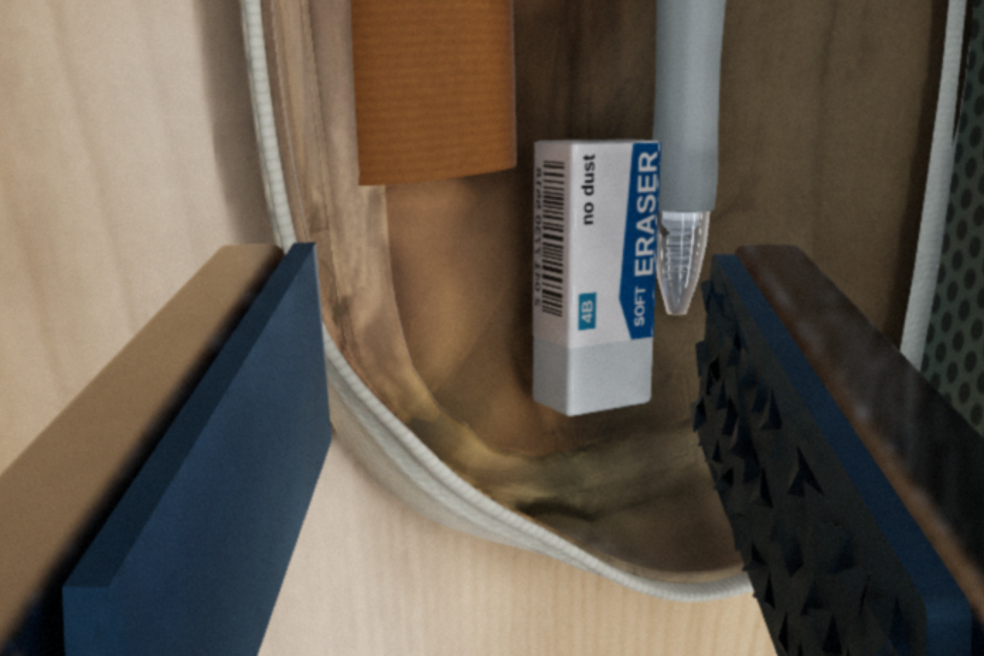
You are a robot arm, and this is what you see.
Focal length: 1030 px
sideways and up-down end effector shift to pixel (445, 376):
Left by 0.010m; down by 0.029m.
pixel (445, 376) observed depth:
0.160m.
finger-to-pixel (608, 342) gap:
0.067m.
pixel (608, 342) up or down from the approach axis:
Down.
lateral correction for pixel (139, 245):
Left.
